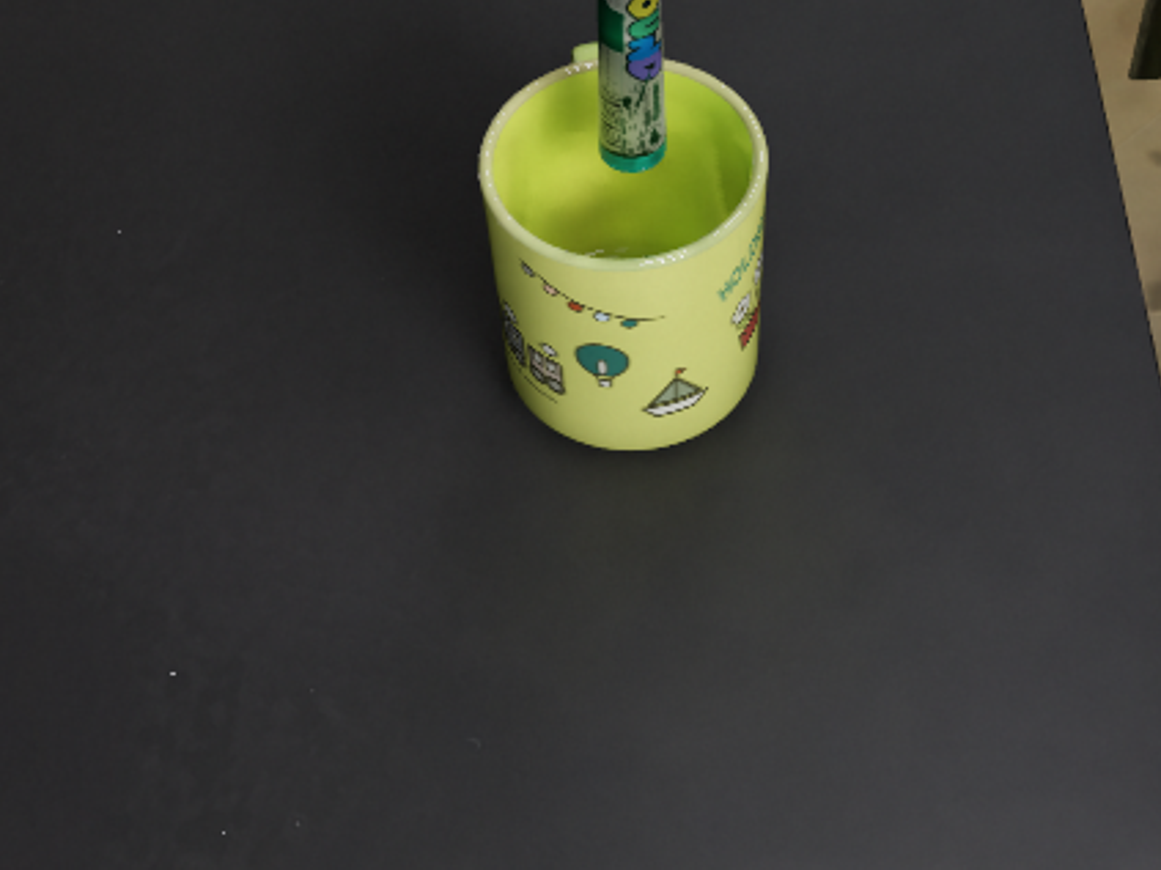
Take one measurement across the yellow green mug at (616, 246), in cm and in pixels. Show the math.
True span: about 8.2 cm
Edges: (488, 239), (762, 254)
Span in pixels = sqrt((762 - 488)^2 + (254 - 239)^2) = 274 px
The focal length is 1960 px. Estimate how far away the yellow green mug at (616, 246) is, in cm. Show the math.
Distance = focal length * true span / span in pixels = 1960 * 8.2 / 274 = 58.7 cm
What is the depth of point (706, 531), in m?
0.606
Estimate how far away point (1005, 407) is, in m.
0.625
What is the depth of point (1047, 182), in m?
0.684
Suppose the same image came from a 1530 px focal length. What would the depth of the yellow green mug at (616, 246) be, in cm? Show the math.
Distance = focal length * true span / span in pixels = 1530 * 8.2 / 274 = 45.8 cm
